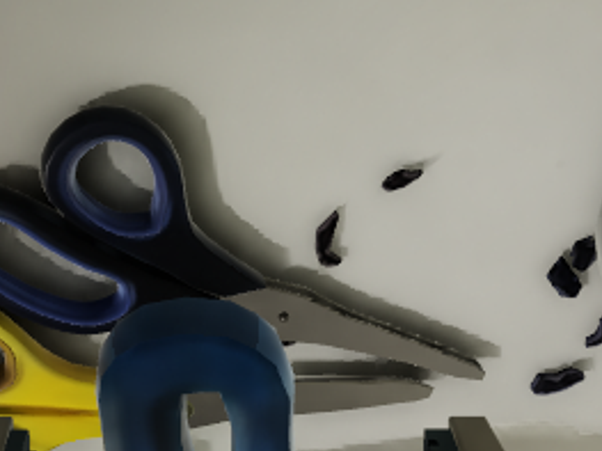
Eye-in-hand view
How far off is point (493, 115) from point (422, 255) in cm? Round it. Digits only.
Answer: 6
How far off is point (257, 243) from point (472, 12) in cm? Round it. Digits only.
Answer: 10
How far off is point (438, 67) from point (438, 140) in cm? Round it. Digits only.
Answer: 3
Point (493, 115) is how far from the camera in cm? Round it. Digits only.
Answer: 46
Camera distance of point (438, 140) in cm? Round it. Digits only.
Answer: 46
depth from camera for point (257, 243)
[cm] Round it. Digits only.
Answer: 46
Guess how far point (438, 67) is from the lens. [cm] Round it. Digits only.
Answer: 44
